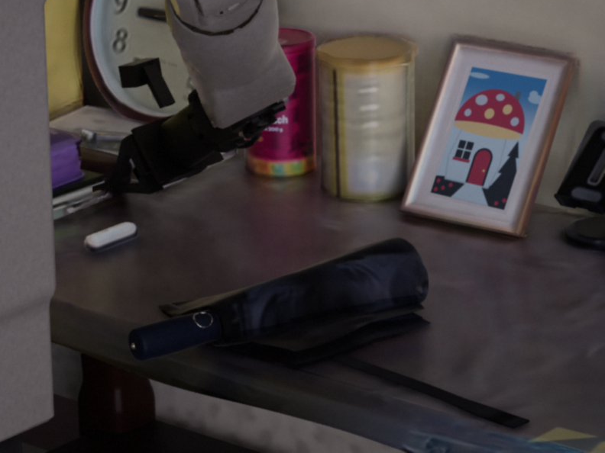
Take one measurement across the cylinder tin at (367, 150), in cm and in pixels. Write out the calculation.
Actual size ≈ 15.0 cm
Opposite edges: (366, 67), (368, 200)
Apparent size = √((368 - 366)² + (200 - 67)²) = 133 px
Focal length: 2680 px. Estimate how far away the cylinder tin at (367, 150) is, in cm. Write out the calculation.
Depth = focal length × actual size / apparent size = 2680 × 15.0 / 133 = 302.3 cm
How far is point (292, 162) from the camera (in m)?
3.019
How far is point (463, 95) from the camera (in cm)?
289.1
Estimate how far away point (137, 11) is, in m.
3.169
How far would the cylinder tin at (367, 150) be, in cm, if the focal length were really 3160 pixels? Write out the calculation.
Depth = focal length × actual size / apparent size = 3160 × 15.0 / 133 = 356.4 cm
